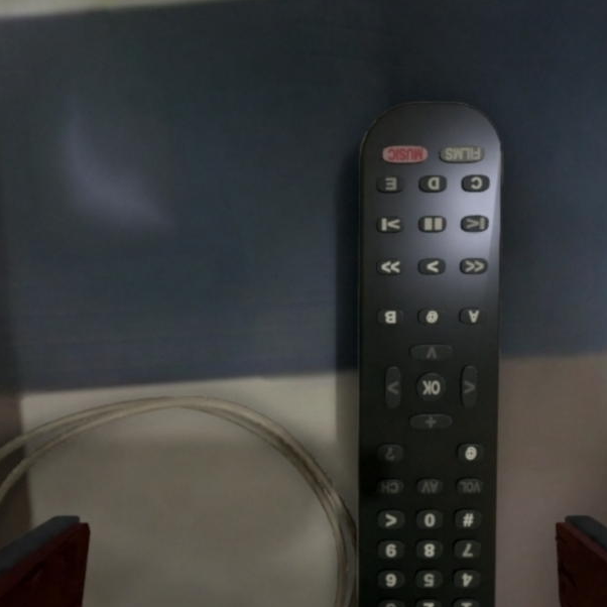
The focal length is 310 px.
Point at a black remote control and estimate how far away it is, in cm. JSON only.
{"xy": [404, 594], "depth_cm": 12.1}
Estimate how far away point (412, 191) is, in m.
0.111
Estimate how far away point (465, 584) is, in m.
0.119
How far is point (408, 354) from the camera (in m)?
0.115
